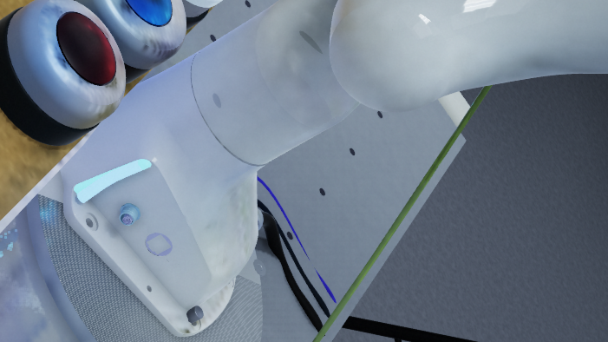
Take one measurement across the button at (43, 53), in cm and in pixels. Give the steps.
Real size ≈ 7.0 cm
Edges: (14, 9), (93, 128)
Size in pixels = √((93 − 14)² + (128 − 9)²) = 143 px
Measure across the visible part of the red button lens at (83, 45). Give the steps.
Real size ≈ 3.9 cm
Edges: (63, 15), (108, 82)
Size in pixels = √((108 − 63)² + (82 − 15)²) = 81 px
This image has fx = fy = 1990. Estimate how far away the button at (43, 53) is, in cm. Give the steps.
Distance = focal length × real size / size in pixels = 1990 × 7.0 / 143 = 97.4 cm
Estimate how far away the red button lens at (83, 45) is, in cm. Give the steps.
Distance = focal length × real size / size in pixels = 1990 × 3.9 / 81 = 95.8 cm
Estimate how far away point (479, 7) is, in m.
1.461
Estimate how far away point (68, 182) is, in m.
1.656
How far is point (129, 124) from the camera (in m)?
1.642
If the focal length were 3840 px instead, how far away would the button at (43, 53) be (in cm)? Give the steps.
Distance = focal length × real size / size in pixels = 3840 × 7.0 / 143 = 188.0 cm
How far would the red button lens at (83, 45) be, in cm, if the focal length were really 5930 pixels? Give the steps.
Distance = focal length × real size / size in pixels = 5930 × 3.9 / 81 = 285.5 cm
